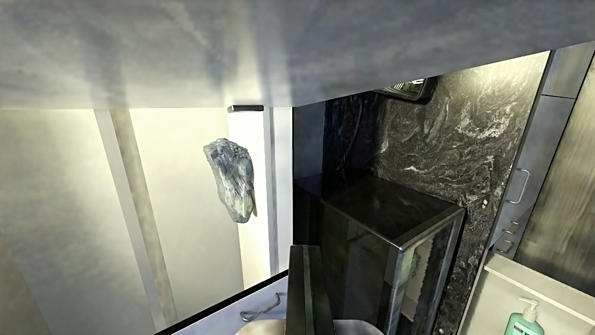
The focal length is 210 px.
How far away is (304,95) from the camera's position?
0.30 metres

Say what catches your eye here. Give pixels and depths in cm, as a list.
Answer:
- cabinet door [544,130]: 69.5 cm
- hand sanitizer [524,323]: 63.9 cm

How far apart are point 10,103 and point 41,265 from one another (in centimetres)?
55.4

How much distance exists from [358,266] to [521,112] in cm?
54.1

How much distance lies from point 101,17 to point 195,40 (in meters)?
0.03

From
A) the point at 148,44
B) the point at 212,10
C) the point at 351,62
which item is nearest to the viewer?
the point at 212,10

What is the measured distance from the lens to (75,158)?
1.650 ft

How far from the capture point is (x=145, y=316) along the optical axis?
0.69m

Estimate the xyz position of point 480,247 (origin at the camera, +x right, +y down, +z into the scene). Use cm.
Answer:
(53.2, 23.3, 59.9)

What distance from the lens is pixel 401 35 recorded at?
0.11 metres

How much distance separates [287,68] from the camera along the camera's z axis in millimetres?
161

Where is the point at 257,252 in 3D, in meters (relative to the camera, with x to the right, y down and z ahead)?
(-0.123, 0.263, 0.637)

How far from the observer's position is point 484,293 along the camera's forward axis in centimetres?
75.1

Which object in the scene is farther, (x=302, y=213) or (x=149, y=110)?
(x=302, y=213)

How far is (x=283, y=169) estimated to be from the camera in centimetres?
51.1

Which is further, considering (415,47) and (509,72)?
(509,72)

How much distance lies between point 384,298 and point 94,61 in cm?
61.6

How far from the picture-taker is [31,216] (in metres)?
0.49
